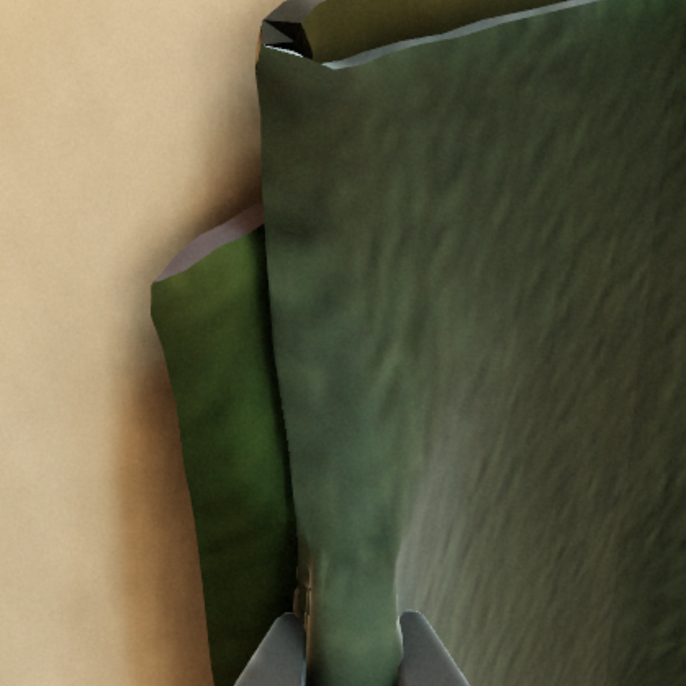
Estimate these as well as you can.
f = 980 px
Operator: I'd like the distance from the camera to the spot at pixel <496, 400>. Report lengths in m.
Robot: 0.128
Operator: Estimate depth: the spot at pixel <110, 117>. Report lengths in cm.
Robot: 9.7
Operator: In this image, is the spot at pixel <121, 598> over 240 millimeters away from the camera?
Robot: No.
